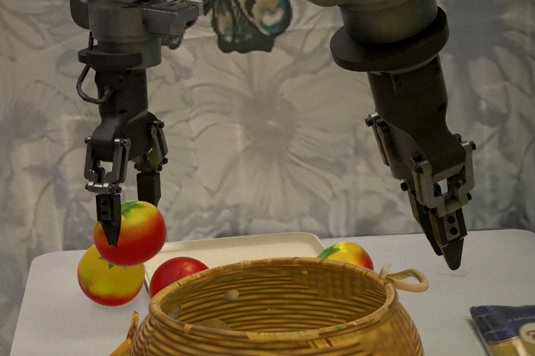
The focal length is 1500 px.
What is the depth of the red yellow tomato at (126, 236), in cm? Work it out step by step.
Real size ~ 7.4 cm
Opposite edges: (101, 256), (160, 212)
Size in the image = sqrt((160 - 101)**2 + (256 - 212)**2) = 74 px
Distance from the camera = focal length * real size / size in the image = 1500 * 7.4 / 74 = 150.0 cm
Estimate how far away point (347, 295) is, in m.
1.33
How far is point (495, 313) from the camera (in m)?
1.50
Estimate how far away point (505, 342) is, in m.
1.44
